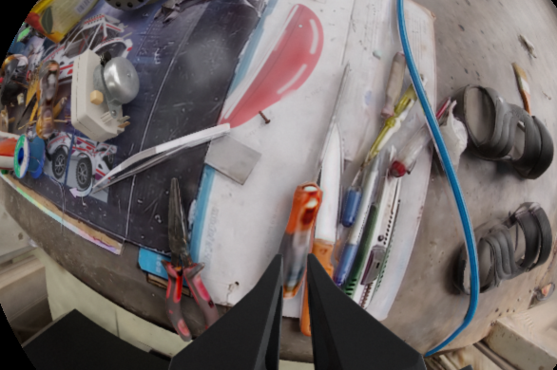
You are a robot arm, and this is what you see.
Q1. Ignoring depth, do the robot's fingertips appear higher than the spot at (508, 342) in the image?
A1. yes

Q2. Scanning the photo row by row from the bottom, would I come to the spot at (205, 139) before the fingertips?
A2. no

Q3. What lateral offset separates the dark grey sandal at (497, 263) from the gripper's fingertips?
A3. right: 9.5 in

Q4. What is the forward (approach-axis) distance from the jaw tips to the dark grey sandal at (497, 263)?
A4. 1.2 in

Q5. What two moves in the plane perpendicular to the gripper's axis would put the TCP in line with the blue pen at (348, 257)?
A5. right: 1.8 in, then down: 1.9 in

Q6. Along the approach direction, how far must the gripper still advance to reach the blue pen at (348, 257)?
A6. 2.0 in

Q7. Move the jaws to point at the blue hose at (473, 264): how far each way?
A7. right: 6.4 in, then down: 1.7 in

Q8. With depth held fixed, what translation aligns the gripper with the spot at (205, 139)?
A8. left: 2.8 in, then up: 1.7 in

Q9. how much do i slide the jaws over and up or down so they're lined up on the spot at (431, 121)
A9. right: 4.8 in, then up: 2.5 in

